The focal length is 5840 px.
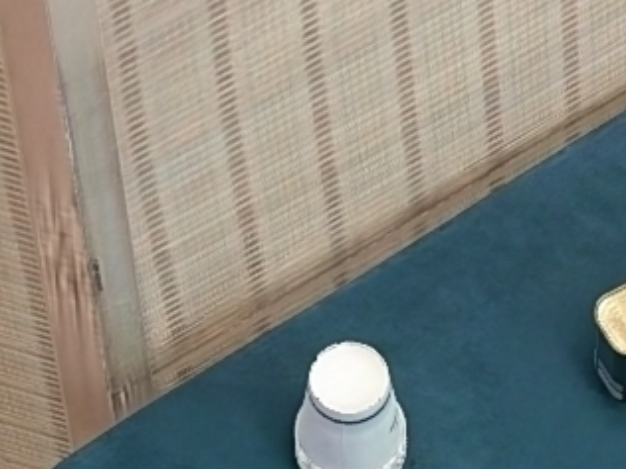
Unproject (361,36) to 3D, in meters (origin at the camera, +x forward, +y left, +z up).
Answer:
(3.813, -0.032, 0.129)

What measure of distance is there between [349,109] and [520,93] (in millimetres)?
167

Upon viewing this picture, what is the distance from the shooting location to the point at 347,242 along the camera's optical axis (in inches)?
158.52

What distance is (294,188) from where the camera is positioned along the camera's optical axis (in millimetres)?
3924

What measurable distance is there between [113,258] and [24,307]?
109mm

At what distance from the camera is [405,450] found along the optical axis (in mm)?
3917

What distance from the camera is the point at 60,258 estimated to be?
3.848 m

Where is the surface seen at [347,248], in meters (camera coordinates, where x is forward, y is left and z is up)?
(4.033, -0.024, -0.010)

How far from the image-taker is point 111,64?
12.031ft

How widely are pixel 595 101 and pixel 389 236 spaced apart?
17.3 centimetres

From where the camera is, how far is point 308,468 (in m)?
3.905

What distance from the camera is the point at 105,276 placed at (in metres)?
3.867

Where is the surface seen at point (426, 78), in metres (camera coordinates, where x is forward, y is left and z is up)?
(3.907, -0.076, 0.105)

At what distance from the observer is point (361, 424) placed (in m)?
3.832

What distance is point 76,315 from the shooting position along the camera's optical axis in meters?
3.914

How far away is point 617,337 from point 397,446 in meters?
0.165
